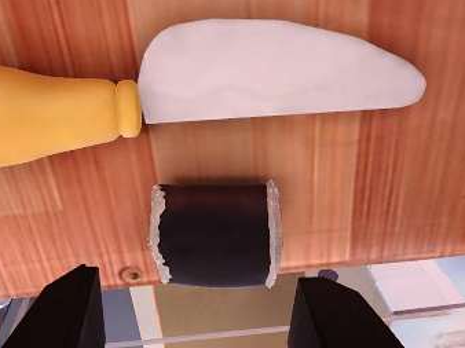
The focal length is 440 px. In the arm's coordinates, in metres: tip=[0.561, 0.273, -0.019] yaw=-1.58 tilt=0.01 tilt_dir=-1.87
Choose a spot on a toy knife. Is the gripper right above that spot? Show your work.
Toy knife: at (273, 73)
Spot straight below the gripper: (196, 254)
Gap right in the image ≈ 0.021 m
Gap up in the image ≈ 0.041 m
Image right, in the arm's axes = (cos(yaw), sin(yaw)) = (cos(-1.58), sin(-1.58)) = (-0.009, -1.000)
Image up, in the arm's axes = (-sin(yaw), cos(yaw)) = (1.000, -0.009)
Move = gap right × image right + gap up × image up = 0.021 × (-0.009, -1.000) + 0.041 × (1.000, -0.009) = (0.041, -0.021) m
New position = tip + move = (0.561, 0.273) + (0.041, -0.021) = (0.602, 0.252) m
Length of the move = √(0.041² + (-0.021)²) = 0.046 m
Lined up (within 0.02 m)? 0.046 ≥ 0.02, so no
